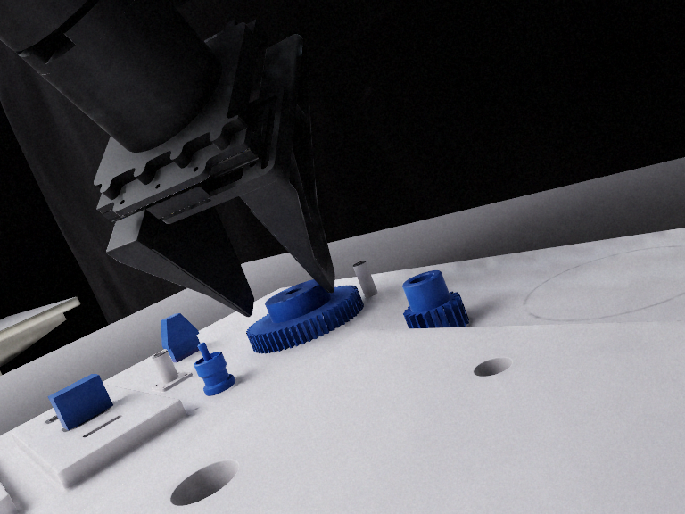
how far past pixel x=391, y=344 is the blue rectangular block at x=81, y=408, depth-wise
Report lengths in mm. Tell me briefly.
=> Roughly 73 millimeters.
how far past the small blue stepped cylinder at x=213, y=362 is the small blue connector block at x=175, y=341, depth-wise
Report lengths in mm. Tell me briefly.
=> Roughly 92 millimeters.
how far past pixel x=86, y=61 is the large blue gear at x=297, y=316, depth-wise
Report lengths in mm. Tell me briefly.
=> Roughly 80 millimeters.
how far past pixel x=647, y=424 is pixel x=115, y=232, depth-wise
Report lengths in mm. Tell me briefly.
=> Roughly 171 millimeters.
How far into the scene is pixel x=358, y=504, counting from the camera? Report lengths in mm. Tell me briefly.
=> 102 millimeters from the camera.
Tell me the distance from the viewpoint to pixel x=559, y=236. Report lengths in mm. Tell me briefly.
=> It's 308 millimeters away.
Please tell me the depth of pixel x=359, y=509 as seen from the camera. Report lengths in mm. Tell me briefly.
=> The camera is 100 millimeters from pixel x=359, y=509.
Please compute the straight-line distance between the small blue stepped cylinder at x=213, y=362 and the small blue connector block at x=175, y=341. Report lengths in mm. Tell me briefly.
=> Around 102 millimeters.
